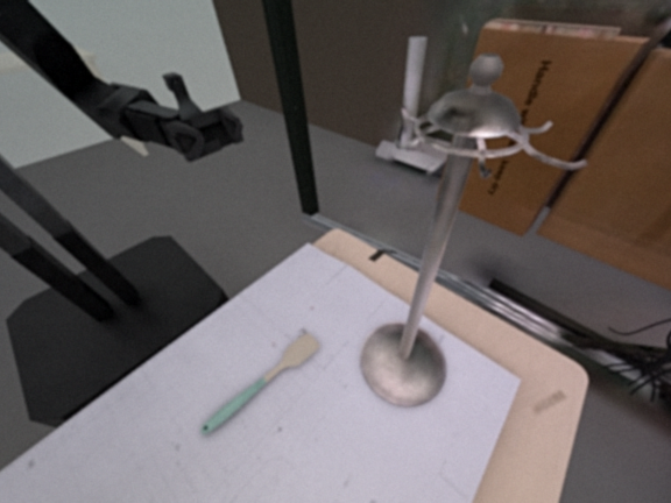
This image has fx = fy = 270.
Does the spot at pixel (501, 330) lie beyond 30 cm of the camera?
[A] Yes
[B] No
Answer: A
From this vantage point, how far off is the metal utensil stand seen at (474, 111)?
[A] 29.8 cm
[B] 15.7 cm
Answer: B
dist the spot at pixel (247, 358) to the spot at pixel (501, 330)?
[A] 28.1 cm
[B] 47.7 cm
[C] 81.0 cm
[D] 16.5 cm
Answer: B
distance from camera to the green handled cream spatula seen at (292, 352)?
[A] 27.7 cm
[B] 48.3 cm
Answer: B
